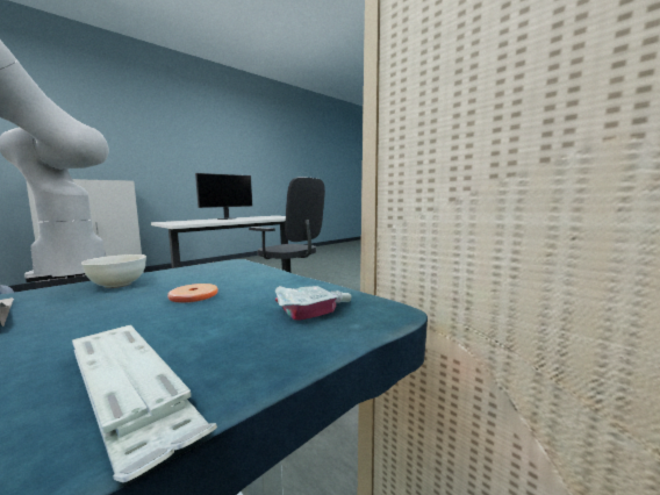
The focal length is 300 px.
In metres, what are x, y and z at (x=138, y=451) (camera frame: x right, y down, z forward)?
(-0.135, 0.145, 0.218)

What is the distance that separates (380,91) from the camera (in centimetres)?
54.9

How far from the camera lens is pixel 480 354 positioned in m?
0.473

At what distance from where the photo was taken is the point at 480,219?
447 millimetres

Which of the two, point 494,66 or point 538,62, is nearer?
point 538,62

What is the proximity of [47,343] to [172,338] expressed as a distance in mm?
164

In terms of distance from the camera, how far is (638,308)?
0.333 meters

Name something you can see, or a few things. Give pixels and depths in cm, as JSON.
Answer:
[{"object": "orange ring toy", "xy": [192, 289], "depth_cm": 59.8}, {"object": "cream bowl", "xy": [121, 271], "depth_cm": 64.2}, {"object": "long white slotted bar", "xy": [129, 427], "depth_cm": 23.4}]

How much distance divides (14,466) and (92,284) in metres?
0.598

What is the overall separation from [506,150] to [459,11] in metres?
0.222

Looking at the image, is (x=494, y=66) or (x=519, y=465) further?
(x=519, y=465)

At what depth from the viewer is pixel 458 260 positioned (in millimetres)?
480

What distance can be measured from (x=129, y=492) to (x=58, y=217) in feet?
2.741

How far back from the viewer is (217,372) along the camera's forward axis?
0.324 meters

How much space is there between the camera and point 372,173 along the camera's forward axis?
579 mm

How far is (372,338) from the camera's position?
1.286 feet

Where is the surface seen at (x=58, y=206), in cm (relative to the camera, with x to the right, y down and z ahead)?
(-69.1, -10.6, 76.9)

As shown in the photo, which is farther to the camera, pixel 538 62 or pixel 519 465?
pixel 519 465
